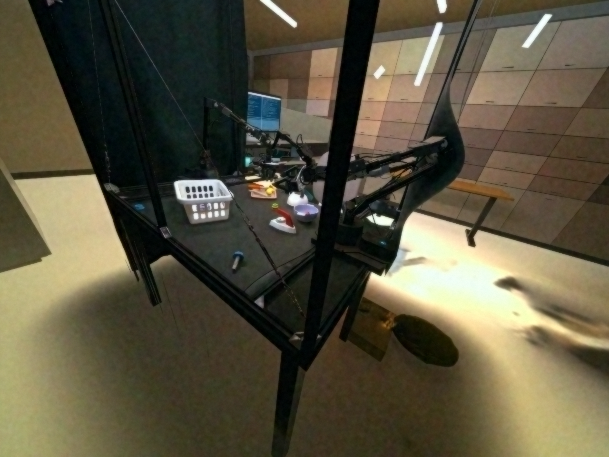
The distance between the lens and the white basket seen at 214,204 is 93.8 cm.
In this photo, of the bowl seen at 305,218 and point 176,96, the more distant one is point 176,96.
From the viewpoint of this photo, point 149,119 is 97.5 cm away.
Ranking point 351,268 and point 162,51 by depth, the farther comes out as point 162,51.
Of the pair point 278,429 and point 200,22, the one farther out is point 200,22.
Seen from the camera, point 156,53 lies at a depth of 90.4 cm.
Going straight from the white basket seen at 214,204 to the bowl seen at 305,218 covers 46.6 cm.
